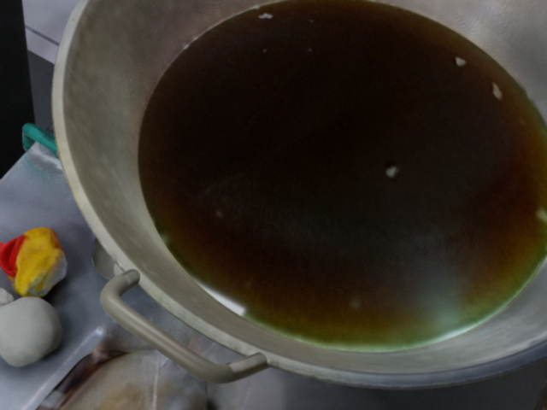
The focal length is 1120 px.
From the viewpoint of this photo, pixel (373, 160) is 119.4 centimetres away.
The scene depth at pixel (478, 93) is 126.0 centimetres.
Along the camera's viewing axis, pixel (457, 228) is 115.9 centimetres out.
Relative to the camera, pixel (87, 143) sits at a depth of 106.7 centimetres.
